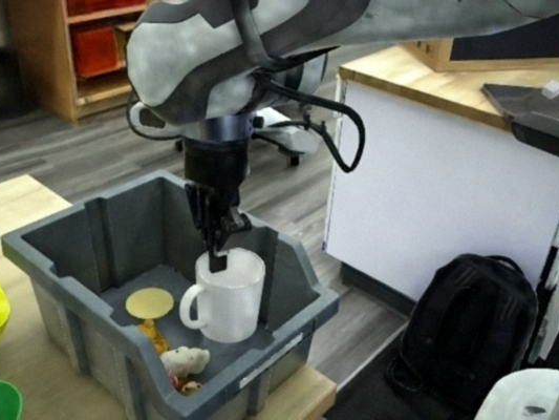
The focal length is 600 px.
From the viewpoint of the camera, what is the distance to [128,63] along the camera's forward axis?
0.49m

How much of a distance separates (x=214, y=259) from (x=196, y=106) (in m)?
0.29

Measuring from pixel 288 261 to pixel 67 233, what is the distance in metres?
0.31

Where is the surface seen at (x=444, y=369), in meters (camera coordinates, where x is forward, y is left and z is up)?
(1.891, -0.516, -0.499)

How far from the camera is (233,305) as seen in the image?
678 mm

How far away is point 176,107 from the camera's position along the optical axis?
0.47 metres

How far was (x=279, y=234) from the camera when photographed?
2.640ft

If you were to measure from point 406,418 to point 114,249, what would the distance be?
129.7 centimetres

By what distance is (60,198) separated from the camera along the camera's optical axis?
46.26 inches

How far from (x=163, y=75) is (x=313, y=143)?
0.24m

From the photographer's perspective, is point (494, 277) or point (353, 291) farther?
point (353, 291)

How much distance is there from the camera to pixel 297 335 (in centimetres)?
72.9

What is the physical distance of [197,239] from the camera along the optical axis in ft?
3.01

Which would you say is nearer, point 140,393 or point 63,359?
point 140,393

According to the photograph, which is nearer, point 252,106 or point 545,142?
point 252,106

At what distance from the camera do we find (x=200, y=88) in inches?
17.56

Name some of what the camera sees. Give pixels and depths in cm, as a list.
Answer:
- white cup (228, 301): 67.4 cm
- rucksack (480, 314): 178.4 cm

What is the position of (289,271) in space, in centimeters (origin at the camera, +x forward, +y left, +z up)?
(80.2, -1.4, -8.2)
